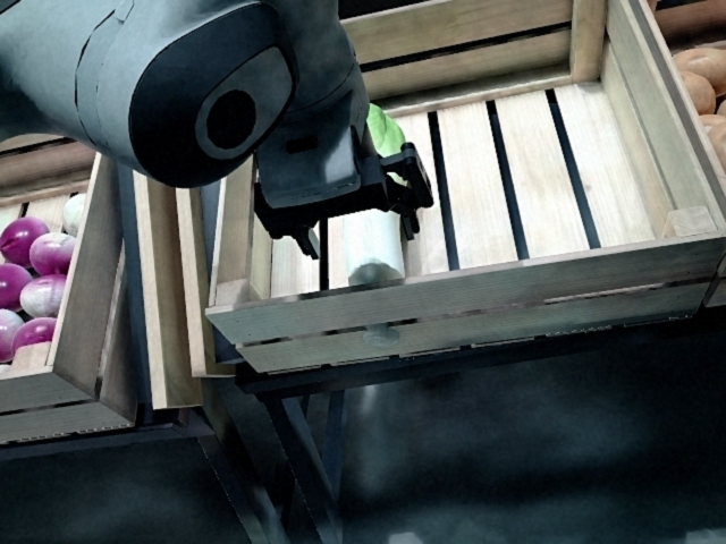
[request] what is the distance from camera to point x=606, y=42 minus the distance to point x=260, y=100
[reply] about 393 millimetres
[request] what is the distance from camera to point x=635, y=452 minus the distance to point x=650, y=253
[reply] about 433 millimetres
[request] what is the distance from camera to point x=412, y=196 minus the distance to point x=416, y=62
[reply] about -237 millimetres
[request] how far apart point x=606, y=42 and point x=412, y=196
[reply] about 366 millimetres
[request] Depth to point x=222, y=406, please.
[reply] about 782 millimetres
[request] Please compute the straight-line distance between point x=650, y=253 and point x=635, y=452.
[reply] about 546 millimetres
